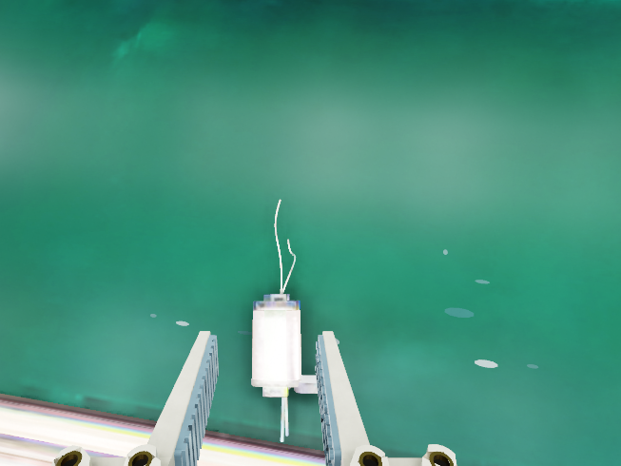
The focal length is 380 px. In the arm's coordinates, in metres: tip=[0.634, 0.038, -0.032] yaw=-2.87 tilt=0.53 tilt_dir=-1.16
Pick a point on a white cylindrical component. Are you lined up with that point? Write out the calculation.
White cylindrical component: pixel (278, 369)
Where the gripper would land: (274, 342)
Error right in the picture ≈ 0.002 m
Error up in the picture ≈ -0.013 m
Picture right, in the arm's axes = (cos(yaw), sin(yaw)) = (cos(-2.87), sin(-2.87)) = (-0.963, -0.268)
Picture up, in the arm's axes = (-sin(yaw), cos(yaw)) = (0.268, -0.963)
Move = error right × picture right + error up × picture up = 0.002 × (-0.963, -0.268) + (-0.013) × (0.268, -0.963) = (-0.005, 0.012) m
Target = tip + move = (0.634, 0.038) + (-0.005, 0.012) = (0.629, 0.050) m
Distance to move = √((-0.005)² + 0.012²) = 0.013 m
Lined up (within 0.02 m)? 0.013 < 0.02, so yes
